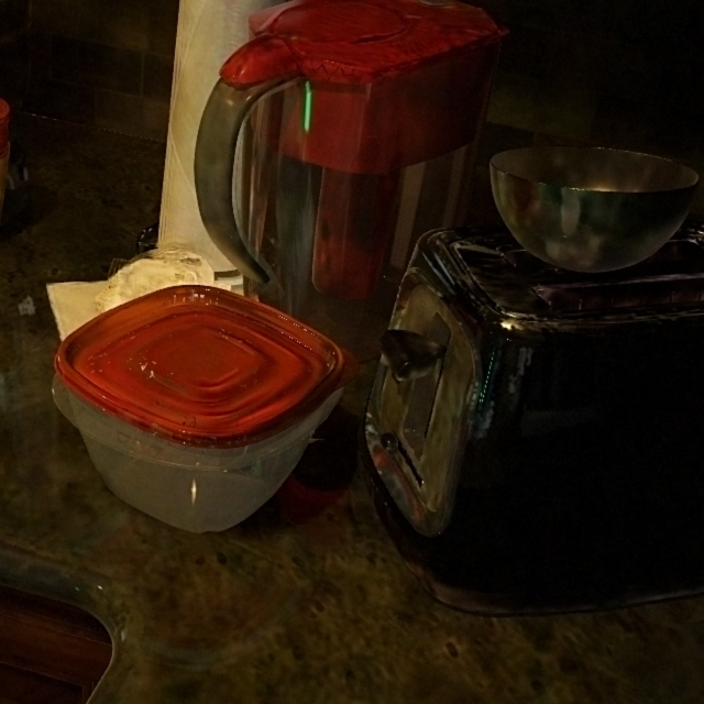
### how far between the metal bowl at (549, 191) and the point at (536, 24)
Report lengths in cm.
51.6 cm

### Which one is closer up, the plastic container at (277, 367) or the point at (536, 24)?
the plastic container at (277, 367)

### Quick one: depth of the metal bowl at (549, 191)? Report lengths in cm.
69.9 cm

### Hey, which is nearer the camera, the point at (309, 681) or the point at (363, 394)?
the point at (309, 681)

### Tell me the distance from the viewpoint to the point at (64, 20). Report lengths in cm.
127.7 cm

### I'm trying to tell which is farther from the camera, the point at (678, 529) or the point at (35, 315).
the point at (35, 315)

